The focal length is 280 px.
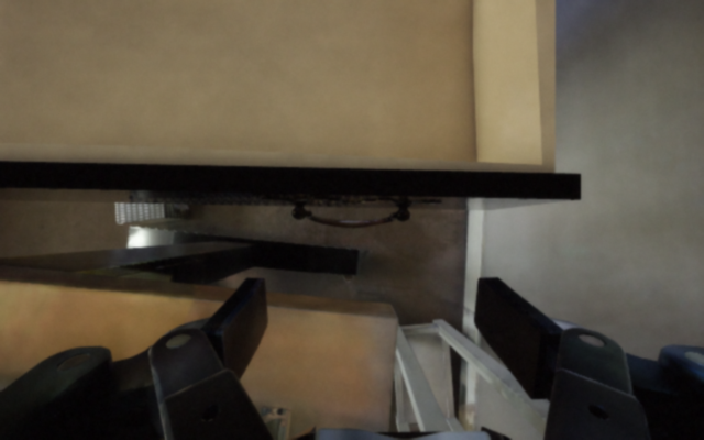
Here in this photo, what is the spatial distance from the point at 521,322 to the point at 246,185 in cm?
11.8

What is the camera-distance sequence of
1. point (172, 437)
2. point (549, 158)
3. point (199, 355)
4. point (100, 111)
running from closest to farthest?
point (172, 437) → point (199, 355) → point (549, 158) → point (100, 111)

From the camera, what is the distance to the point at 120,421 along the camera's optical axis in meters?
0.061

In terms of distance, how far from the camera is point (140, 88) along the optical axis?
7.95 inches

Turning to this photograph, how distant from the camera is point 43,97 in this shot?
0.201 metres

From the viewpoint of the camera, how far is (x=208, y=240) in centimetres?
72.1

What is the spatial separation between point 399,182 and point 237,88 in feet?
0.498

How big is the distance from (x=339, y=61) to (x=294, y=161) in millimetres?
114

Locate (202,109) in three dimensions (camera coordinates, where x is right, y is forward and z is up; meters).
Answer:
(-0.109, 0.202, 0.080)

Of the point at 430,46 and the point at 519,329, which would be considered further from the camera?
the point at 430,46

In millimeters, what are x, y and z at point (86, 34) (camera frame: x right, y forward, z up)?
(-194, 203, 135)

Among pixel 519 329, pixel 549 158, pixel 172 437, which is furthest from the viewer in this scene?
pixel 549 158

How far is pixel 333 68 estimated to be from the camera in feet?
0.667

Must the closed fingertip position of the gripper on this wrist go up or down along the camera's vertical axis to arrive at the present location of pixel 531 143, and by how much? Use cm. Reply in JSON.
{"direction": "up", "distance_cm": 6.9}

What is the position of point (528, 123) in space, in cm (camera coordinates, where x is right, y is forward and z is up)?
(9.2, 14.4, 5.0)

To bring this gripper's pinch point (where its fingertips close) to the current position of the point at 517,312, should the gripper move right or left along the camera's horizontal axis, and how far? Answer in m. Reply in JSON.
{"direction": "right", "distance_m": 0.042}

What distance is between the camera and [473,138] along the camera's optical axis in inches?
7.98

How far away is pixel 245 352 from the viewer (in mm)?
89

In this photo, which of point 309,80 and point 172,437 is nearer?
point 172,437

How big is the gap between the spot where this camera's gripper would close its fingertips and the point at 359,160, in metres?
0.060

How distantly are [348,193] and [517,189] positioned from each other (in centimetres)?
7.8

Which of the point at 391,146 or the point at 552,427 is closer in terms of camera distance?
the point at 552,427

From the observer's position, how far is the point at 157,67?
0.202 meters

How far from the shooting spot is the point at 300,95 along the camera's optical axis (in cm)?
20.3

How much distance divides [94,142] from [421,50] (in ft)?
0.814

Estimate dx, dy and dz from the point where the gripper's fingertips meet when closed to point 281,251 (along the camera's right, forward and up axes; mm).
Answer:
(-193, 599, -52)

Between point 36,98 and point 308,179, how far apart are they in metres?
0.232
